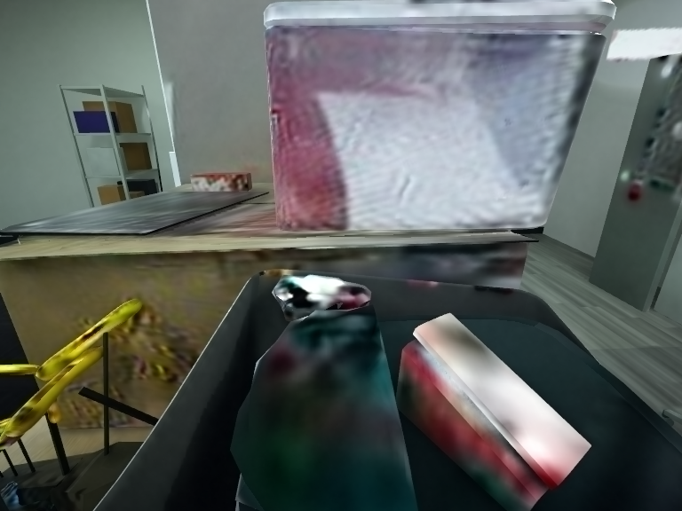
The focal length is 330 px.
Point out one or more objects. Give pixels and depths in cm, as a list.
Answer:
- yellow bars [59,365]: 39.5 cm
- dark grey sheet [120,213]: 60.9 cm
- plastic bin [445,90]: 43.5 cm

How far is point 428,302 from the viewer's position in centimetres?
41.3

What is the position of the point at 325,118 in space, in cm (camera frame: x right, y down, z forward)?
(-2.1, -18.7, 44.5)

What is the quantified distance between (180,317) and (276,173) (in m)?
0.255

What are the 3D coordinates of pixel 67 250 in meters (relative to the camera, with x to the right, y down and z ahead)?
(-0.356, -0.006, 0.423)

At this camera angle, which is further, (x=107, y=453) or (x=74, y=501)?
(x=107, y=453)

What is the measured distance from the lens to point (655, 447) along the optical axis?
0.214 metres

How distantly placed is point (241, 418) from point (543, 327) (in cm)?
31.2

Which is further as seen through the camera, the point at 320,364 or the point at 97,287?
the point at 97,287

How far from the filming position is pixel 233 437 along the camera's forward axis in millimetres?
214

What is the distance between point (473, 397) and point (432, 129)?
36.9 centimetres

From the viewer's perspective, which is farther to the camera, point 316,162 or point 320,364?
point 316,162

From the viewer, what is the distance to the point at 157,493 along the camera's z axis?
0.197 meters

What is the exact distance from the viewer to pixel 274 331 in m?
0.418

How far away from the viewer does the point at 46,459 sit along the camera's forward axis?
1.664 feet

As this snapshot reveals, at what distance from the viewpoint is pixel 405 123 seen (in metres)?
0.448

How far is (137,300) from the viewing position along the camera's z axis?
46.3 cm

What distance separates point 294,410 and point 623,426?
0.760ft
